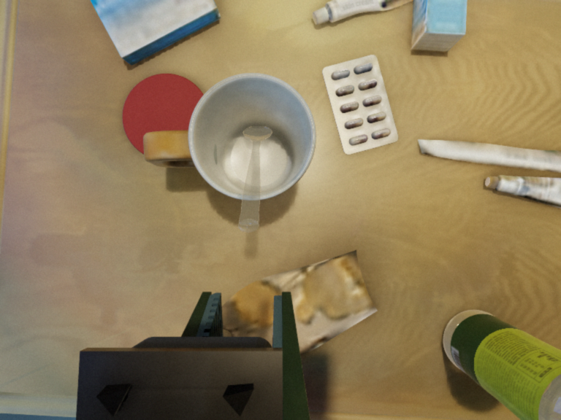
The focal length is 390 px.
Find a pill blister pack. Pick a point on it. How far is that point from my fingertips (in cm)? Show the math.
Where the fingertips would meet: pixel (247, 319), depth ≈ 15.6 cm
Pill blister pack: pixel (362, 113), depth ≈ 40.2 cm
Ahead = object depth − fingertip depth = 40.2 − 15.6 = 24.6 cm
Right of the fingertips ≈ 9.7 cm
Down from the fingertips ≈ -14.3 cm
Distance = √(ahead² + right² + down²) = √(24.6² + 9.7² + (-14.3)²) = 30.1 cm
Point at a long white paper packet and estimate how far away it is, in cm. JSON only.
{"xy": [445, 149], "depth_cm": 39.9}
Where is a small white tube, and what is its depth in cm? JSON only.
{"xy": [536, 189], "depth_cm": 39.5}
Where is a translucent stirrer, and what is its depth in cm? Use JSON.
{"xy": [253, 170], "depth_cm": 30.0}
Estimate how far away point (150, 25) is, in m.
0.374
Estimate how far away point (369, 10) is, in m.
0.397
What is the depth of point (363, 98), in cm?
40.2
